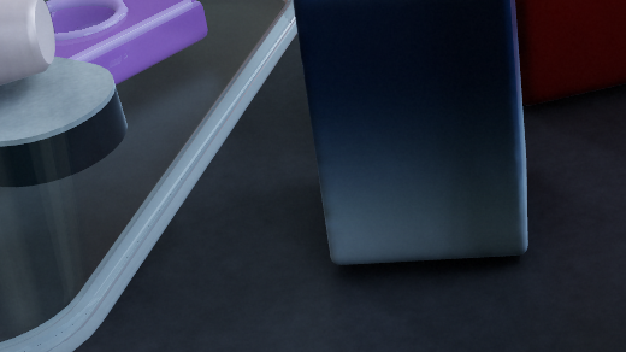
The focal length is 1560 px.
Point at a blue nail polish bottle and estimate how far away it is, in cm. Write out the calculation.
Location: (452, 135)
Edges: (307, 95), (521, 80)
Apparent span = √((521 - 307)² + (95 - 80)²) = 215 px
Physical span ≈ 2.6 cm
Depth = focal length × physical span / apparent span = 1560 × 2.6 / 215 = 18.9 cm
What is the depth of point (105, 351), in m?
0.19
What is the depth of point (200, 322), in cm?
19.6
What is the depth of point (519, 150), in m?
0.19
